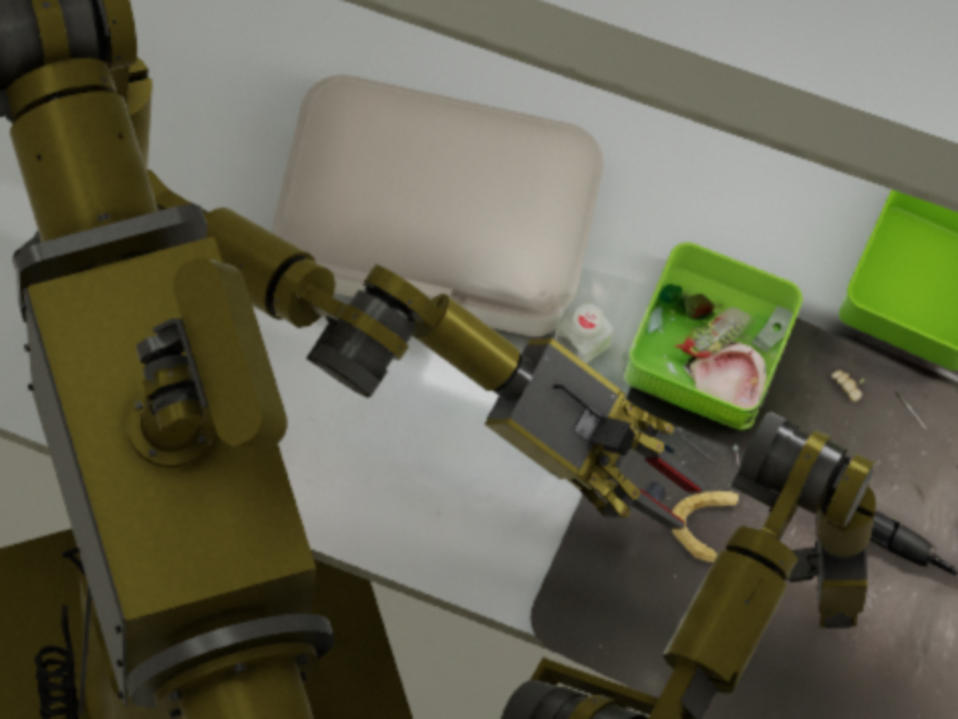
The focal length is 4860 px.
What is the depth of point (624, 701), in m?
4.15
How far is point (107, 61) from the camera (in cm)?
417.5
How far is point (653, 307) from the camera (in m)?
4.58
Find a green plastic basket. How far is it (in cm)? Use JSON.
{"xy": [731, 276], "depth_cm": 459.0}
